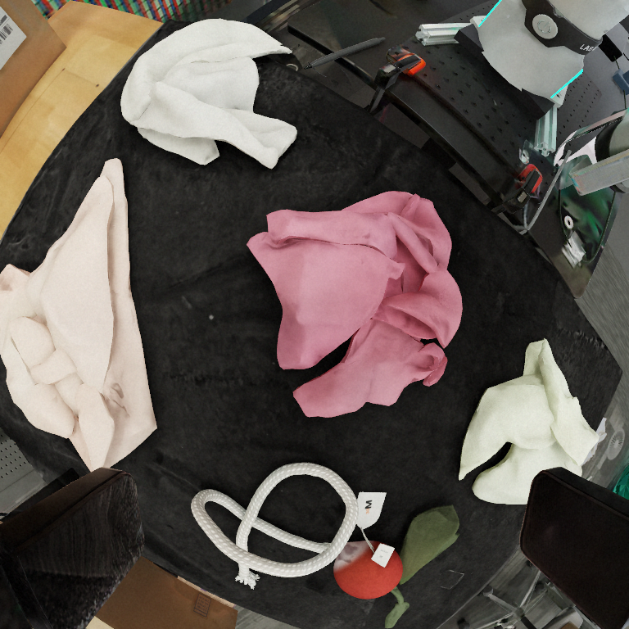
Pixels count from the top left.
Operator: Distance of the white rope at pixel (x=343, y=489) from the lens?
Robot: Approx. 28.8 cm.
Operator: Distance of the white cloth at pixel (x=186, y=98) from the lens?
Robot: Approx. 23.4 cm.
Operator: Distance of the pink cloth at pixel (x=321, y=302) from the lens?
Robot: Approx. 23.7 cm.
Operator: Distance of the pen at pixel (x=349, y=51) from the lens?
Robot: Approx. 34.0 cm.
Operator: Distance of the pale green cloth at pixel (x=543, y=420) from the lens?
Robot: Approx. 29.4 cm.
